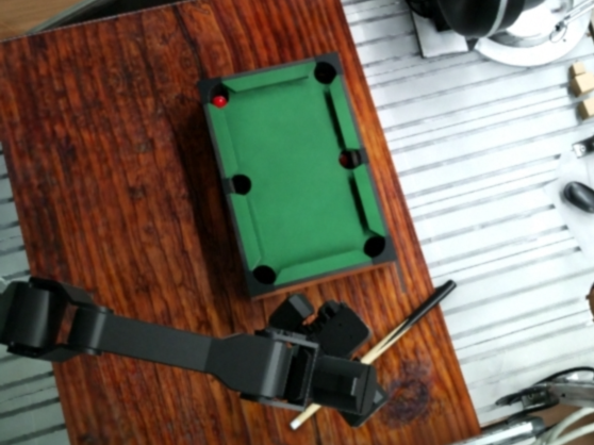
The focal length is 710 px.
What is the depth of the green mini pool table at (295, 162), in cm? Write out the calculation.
Real size ≈ 35.3 cm
Edges: (271, 66), (325, 281)
Size in pixels = √((325 − 271)² + (281 − 66)²) = 222 px
Distance = focal length × real size ÷ size in pixels = 710 × 35.3 ÷ 222 = 112.9 cm
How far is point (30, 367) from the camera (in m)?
1.06
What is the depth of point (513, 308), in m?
1.15
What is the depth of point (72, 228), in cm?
111.0
